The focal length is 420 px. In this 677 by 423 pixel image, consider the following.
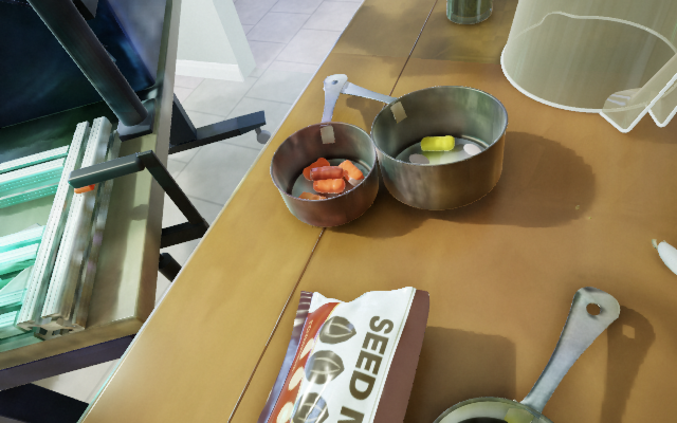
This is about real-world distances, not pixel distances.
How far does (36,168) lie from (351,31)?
387 mm

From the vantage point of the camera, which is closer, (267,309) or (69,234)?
(267,309)

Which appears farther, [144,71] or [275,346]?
[144,71]

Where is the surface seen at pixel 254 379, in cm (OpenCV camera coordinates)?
(-4.6, 9.1, 22.6)

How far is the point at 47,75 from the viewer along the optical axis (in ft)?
1.844

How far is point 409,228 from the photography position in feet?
0.880

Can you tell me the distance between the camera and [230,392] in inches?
8.82

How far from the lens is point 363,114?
1.132ft

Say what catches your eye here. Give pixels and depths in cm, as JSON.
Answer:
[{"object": "reddish cylinder", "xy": [319, 171], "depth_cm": 29.2}, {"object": "large metal container", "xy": [437, 117], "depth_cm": 30.3}]

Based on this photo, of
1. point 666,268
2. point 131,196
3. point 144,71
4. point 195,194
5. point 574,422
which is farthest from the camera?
point 195,194

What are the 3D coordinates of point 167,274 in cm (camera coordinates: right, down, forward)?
(-23.3, 8.6, 56.8)

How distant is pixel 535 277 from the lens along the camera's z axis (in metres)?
0.234

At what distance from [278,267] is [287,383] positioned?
0.081 meters

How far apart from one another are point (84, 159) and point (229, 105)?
1.499 metres

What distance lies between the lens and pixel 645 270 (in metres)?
0.226

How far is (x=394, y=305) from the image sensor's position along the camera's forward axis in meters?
0.201

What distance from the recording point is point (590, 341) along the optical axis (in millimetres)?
190

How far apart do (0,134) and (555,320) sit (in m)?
0.741
